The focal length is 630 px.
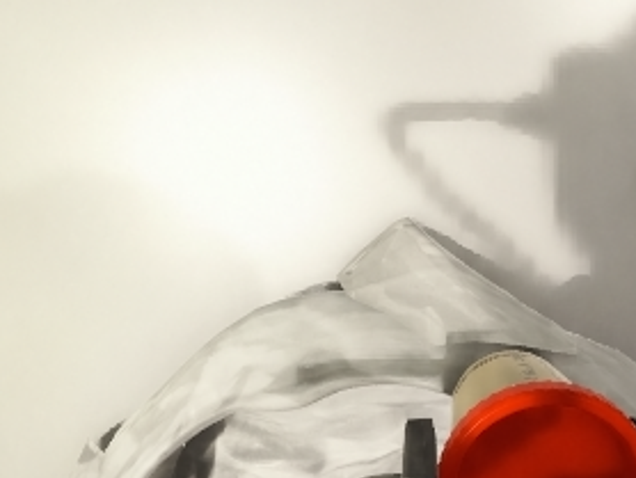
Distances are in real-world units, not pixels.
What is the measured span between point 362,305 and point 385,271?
0.018 meters

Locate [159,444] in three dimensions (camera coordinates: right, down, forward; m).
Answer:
(-0.060, 0.080, 0.247)

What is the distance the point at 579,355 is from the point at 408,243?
0.083 m

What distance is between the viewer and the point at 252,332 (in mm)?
251

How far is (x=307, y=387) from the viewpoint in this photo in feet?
0.769

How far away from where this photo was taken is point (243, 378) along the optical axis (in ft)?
0.810

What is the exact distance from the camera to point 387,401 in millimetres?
284

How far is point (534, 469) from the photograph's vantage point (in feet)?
0.460

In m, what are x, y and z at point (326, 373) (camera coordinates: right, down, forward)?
(0.003, 0.051, 0.234)

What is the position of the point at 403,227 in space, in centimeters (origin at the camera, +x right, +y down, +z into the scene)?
(3.7, -0.5, 26.9)

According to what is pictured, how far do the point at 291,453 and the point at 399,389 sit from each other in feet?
0.197

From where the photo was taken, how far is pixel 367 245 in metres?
0.278

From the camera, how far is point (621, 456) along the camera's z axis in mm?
137

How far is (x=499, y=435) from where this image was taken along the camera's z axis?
14.1 centimetres

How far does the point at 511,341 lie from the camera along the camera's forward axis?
0.214m
